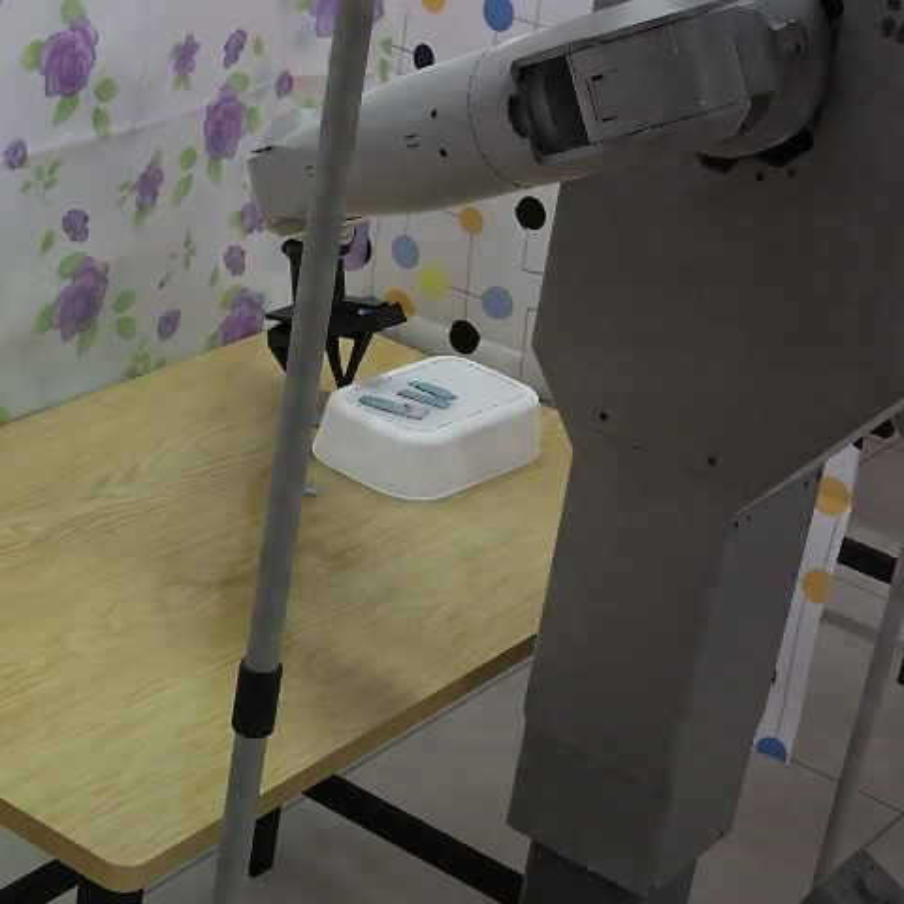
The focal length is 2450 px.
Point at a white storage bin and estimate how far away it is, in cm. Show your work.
Pixel: (392, 445)
Edge pixels: (324, 465), (536, 394)
Apparent span = √((536 − 324)² + (465 − 394)²) = 224 px
Physical span ≈ 24.9 cm
Depth = focal length × physical span / apparent span = 2450 × 24.9 / 224 = 272.3 cm
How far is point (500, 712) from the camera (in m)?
3.619
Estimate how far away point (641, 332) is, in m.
2.015
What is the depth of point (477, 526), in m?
2.467
